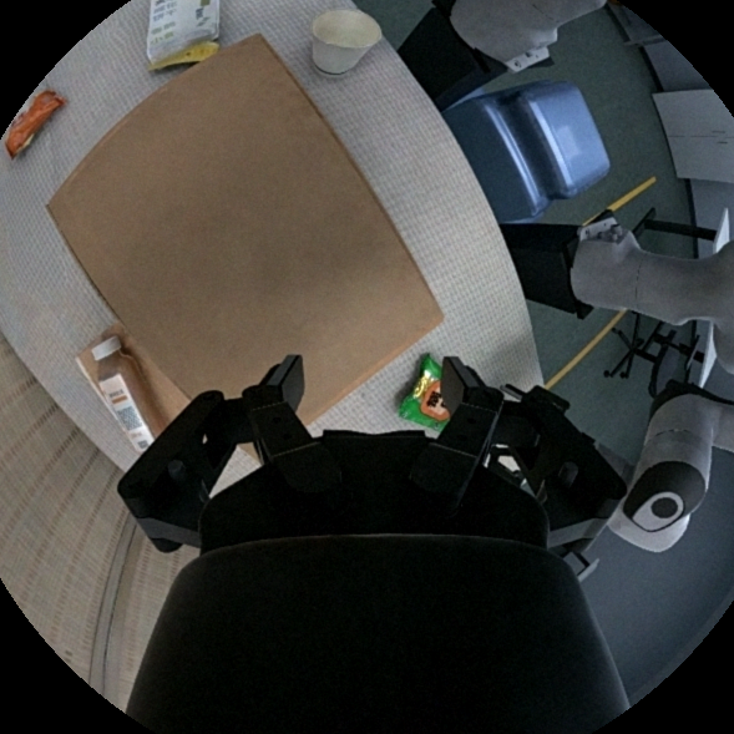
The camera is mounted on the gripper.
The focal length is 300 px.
is the spot at (182, 115) further away than 9.9cm from cam
Write 1 for yes and 0 for no.
Answer:
1
Distance of the brown cardboard box at (271, 227) relative to the spot at (182, 115)? Tell me briefly.
Answer:
approx 13.9cm
From where the camera stands, is the brown drink bottle at (116, 388) or the white paper cup at (334, 57) closer? Tell me briefly.
Answer:
That would be the white paper cup.
Give me the depth of the brown cardboard box at (271, 227). Tell me briefly.
Answer:
Close to 21.7cm.
What depth would a depth sensor at the camera report for the spot at (570, 438)? Tell me briefly.
Answer:
Close to 7.7cm.
Which is further into the scene, the spot at (461, 398) or the spot at (662, 274)? Tell me briefly.
Answer:
The spot at (662, 274), I'd say.
Roughly how far is the brown drink bottle at (116, 388) from the white paper cup at (334, 57) in the actual scene? Tell me briefly.
Answer:
About 46.7cm apart.
